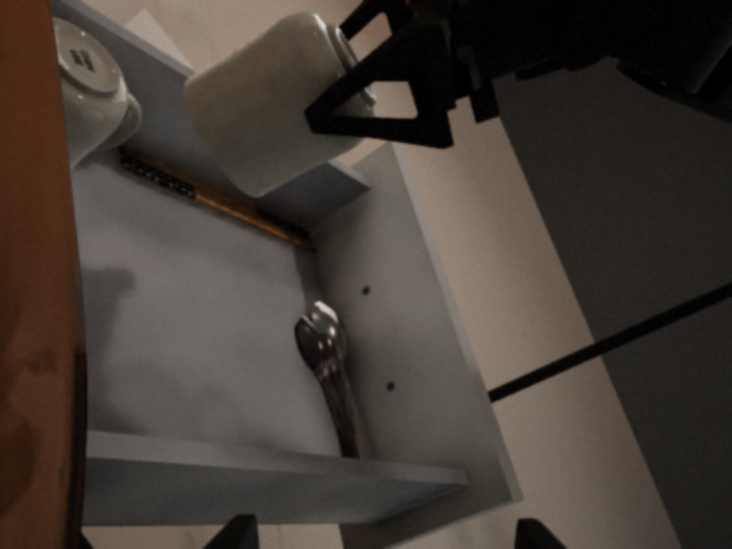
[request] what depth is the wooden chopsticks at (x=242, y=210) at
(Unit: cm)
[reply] 64.7 centimetres.
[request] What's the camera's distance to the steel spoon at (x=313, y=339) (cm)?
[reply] 62.4 centimetres.
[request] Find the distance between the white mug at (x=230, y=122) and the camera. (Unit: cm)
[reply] 38.5 centimetres.
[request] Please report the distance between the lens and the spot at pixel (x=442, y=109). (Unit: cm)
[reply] 36.1 centimetres.
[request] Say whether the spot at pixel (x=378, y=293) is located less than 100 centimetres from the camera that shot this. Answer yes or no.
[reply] Yes.
